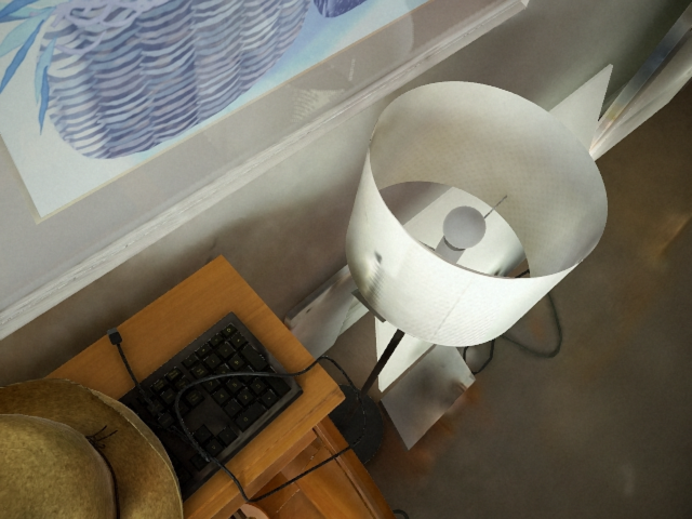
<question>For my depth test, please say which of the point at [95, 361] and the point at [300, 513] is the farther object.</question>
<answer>the point at [300, 513]</answer>
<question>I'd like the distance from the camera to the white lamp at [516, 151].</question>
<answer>0.979 m</answer>
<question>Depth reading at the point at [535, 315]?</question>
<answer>2.182 m</answer>
